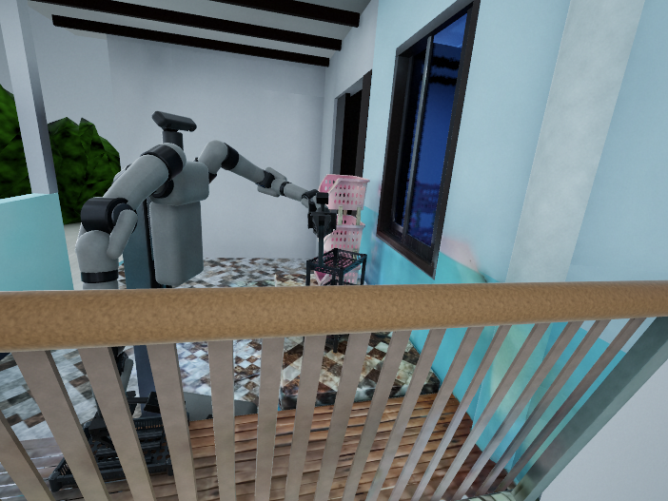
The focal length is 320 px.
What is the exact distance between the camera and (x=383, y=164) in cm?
183.0

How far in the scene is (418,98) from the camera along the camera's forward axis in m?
1.578

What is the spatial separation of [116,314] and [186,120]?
38.44 inches

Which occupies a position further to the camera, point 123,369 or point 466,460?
point 466,460

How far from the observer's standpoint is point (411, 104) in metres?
1.651

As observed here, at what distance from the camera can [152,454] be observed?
33.50 inches

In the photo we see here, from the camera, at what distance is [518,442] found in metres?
0.640

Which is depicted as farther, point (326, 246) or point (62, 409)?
point (326, 246)

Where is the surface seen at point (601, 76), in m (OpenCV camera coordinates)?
(0.516, -0.335, 0.603)

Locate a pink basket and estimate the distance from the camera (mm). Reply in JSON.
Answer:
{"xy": [346, 182], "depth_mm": 1719}

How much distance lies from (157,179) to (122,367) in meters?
0.446

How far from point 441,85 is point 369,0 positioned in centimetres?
133.3

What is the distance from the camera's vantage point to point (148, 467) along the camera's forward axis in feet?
2.556

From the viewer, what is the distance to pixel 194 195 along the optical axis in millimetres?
1084

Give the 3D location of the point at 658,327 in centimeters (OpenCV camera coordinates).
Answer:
(48.9, 11.6, 46.8)

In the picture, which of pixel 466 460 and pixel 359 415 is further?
pixel 359 415

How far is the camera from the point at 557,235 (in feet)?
2.271

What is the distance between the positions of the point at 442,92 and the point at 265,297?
4.210 ft
